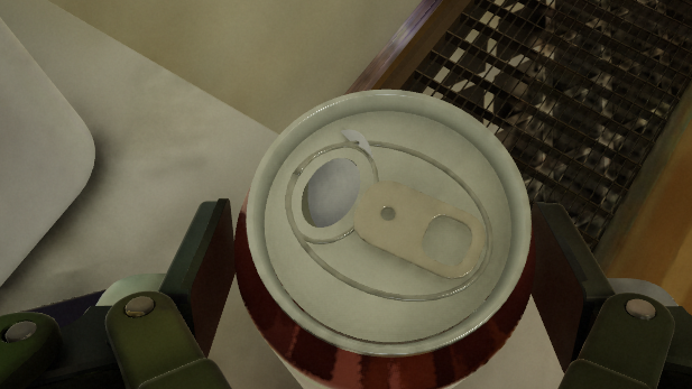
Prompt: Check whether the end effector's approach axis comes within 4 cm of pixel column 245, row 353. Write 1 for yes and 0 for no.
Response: 0

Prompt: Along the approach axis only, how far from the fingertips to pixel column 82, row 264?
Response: 6 cm

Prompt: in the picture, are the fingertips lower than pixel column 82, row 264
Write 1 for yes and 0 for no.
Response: 0

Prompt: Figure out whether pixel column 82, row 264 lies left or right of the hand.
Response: left

